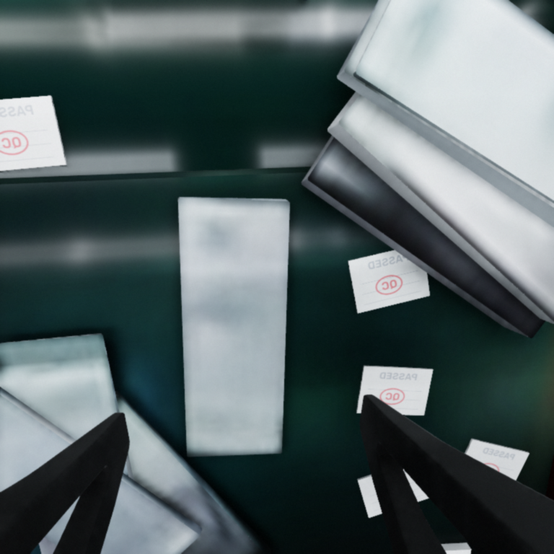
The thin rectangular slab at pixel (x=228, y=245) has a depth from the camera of 18.1 cm.
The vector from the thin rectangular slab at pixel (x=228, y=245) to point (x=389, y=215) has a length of 8.7 cm.
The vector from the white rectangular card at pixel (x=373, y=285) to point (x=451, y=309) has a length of 5.5 cm.
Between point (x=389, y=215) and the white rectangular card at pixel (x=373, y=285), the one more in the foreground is point (x=389, y=215).
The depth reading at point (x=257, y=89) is 17.2 cm.
